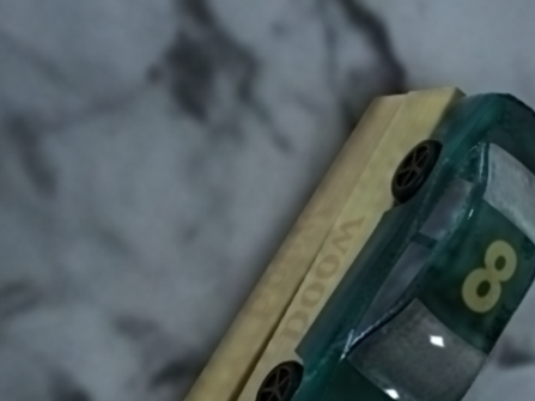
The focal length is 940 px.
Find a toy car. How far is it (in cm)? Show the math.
Position in the image: (510, 176)
Opposite edges: (346, 272), (486, 361)
Apparent size = sqrt((486 - 346)**2 + (361 - 272)**2) = 166 px
True size ~ 2.5 cm
Distance = focal length * true size / apparent size = 940 * 2.5 / 166 = 14.2 cm
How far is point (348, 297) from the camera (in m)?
0.137
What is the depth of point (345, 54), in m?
0.176
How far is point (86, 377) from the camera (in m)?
0.157
